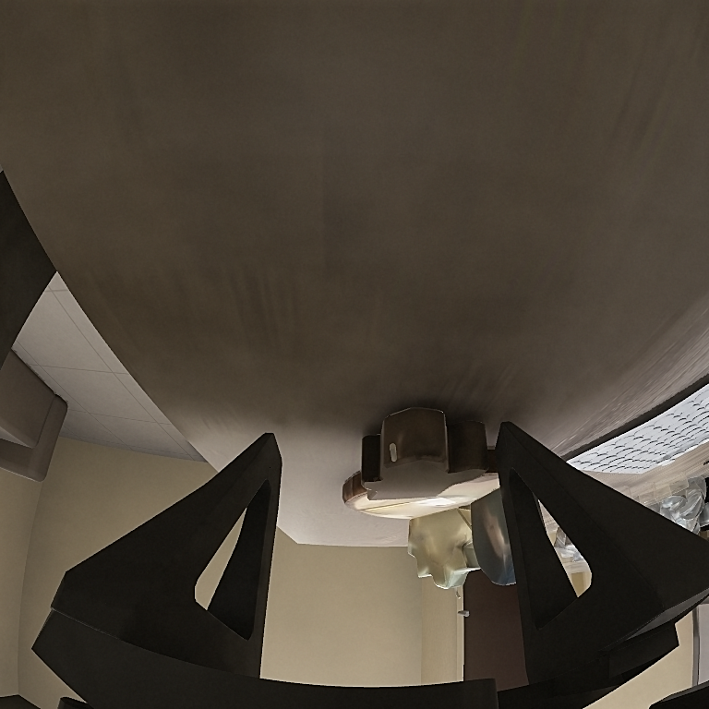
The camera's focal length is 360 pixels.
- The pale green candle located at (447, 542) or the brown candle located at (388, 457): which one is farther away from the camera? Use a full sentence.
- Comparing the brown candle located at (388, 457) and the pale green candle located at (447, 542), the more distant object is the pale green candle.
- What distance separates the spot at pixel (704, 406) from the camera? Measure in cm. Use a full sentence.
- From the lens, the spot at pixel (704, 406) is about 10.8 centimeters away.
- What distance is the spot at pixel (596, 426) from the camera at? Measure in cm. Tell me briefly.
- The depth of the spot at pixel (596, 426) is 12.3 centimeters.
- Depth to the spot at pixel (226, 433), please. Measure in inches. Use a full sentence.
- From the viewpoint of this photo, the spot at pixel (226, 433) is 5.1 inches away.
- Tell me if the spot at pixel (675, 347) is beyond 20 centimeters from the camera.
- no
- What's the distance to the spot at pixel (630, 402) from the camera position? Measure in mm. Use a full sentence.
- In this image, the depth of the spot at pixel (630, 402) is roughly 107 millimeters.
